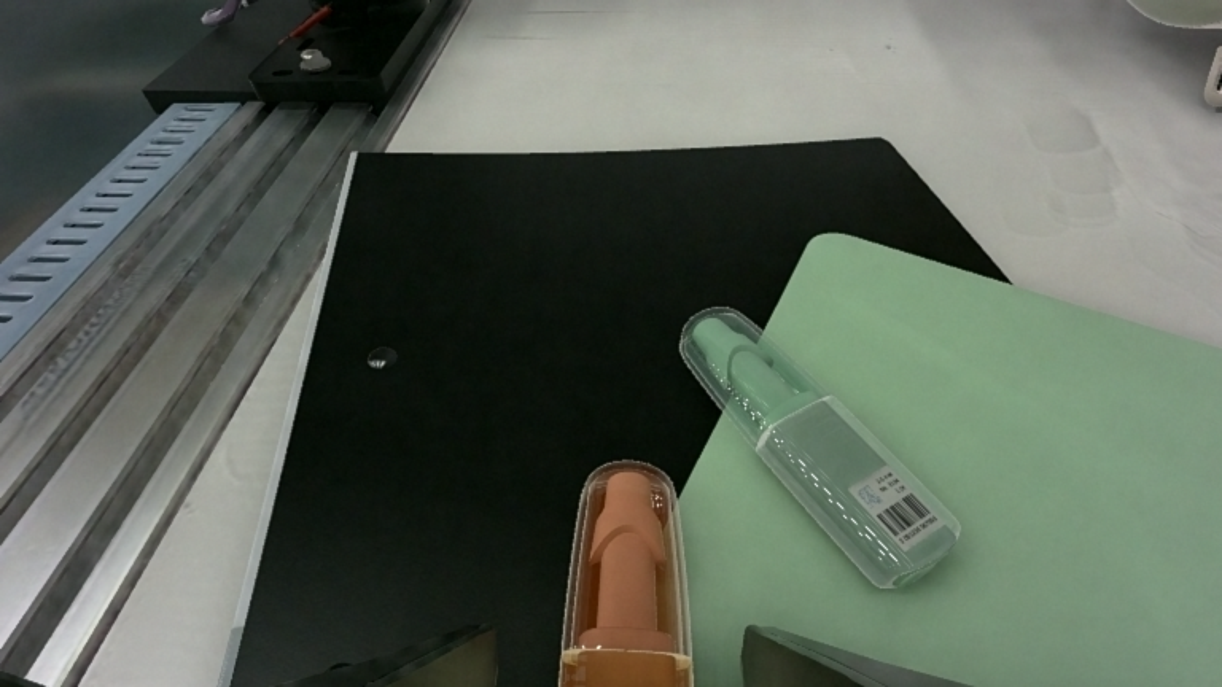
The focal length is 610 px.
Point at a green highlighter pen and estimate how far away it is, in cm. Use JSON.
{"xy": [856, 492], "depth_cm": 13.8}
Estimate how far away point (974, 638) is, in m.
0.131
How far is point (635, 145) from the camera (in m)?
0.288
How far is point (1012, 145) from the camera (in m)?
0.282
